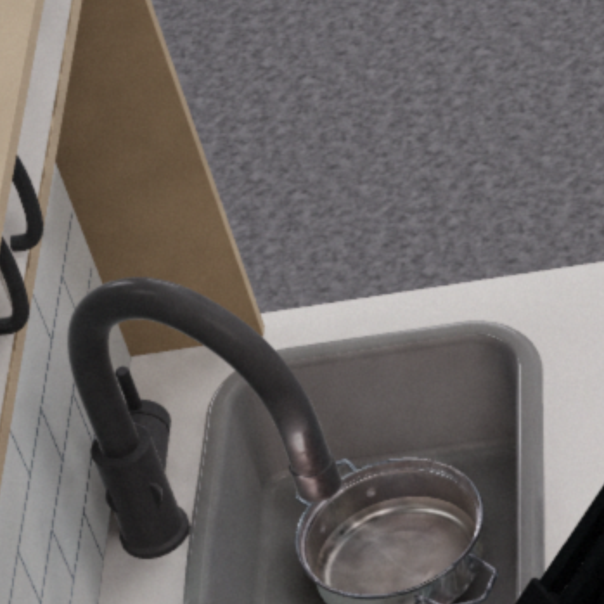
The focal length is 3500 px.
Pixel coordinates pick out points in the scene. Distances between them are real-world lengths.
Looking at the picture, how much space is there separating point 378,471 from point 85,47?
278 millimetres

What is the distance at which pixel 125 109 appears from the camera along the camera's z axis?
180.9 cm

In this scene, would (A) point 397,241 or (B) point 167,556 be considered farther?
(A) point 397,241

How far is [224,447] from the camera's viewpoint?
1849mm

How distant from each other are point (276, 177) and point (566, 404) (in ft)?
4.142

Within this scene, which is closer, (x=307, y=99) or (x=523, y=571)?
(x=523, y=571)

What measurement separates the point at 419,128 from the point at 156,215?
1.216m

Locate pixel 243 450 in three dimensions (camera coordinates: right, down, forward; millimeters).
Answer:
(-32, 80, 1882)

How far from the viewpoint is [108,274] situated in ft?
6.190

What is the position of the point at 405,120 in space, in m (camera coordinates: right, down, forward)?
(0.091, -0.159, 3.068)

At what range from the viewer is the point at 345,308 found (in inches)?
75.27

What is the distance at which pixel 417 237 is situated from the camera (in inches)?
116.00

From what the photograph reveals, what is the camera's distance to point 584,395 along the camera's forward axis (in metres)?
1.814

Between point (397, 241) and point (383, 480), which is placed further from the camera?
point (397, 241)

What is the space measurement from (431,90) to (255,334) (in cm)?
145.5

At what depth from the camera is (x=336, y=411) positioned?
1896 mm

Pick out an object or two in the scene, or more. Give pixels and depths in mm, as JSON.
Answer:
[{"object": "tap spout", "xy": [111, 303], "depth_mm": 1675}, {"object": "silver metal pot", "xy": [431, 516], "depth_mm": 1865}]

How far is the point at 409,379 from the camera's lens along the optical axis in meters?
1.882
